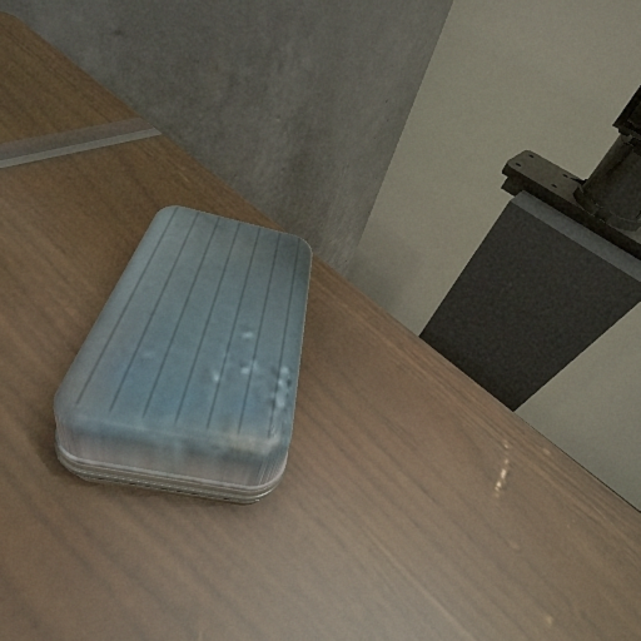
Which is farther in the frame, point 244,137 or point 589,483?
point 244,137

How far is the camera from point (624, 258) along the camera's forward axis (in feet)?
1.284

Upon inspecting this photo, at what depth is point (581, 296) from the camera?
0.406 meters

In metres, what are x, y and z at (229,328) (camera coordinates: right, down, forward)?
(-0.033, 0.003, 0.160)

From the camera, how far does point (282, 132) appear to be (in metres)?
0.769

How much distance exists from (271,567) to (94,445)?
0.074 m

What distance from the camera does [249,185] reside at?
795mm

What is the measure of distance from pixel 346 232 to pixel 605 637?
1.128 m

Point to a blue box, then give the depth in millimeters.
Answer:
[232,495], 150 millimeters

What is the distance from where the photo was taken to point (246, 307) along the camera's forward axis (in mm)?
169

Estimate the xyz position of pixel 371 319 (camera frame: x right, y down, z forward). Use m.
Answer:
(0.029, 0.000, 0.251)

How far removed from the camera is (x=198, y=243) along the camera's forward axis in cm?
18.6

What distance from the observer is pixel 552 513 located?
19.9 cm

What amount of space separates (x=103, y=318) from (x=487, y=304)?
0.409 metres

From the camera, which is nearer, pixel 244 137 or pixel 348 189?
pixel 244 137

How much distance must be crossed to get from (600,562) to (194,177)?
1.011ft

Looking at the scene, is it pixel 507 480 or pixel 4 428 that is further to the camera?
pixel 507 480

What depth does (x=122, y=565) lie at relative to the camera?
0.144 metres
